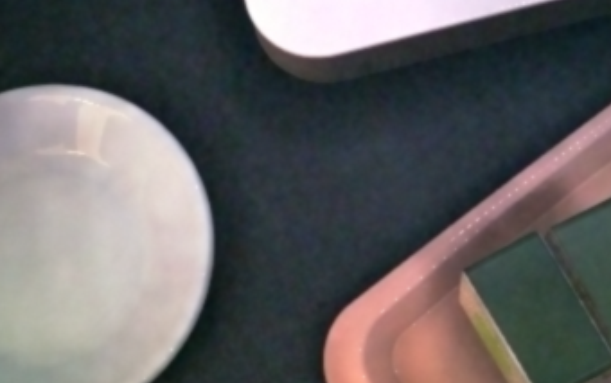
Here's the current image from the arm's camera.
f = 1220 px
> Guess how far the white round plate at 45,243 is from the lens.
34.9 cm
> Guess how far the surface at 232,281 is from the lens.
34.3 cm
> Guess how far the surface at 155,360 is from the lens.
32.7 cm
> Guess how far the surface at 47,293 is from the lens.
34.4 cm
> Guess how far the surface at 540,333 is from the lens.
28.9 cm
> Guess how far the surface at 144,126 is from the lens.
34.7 cm
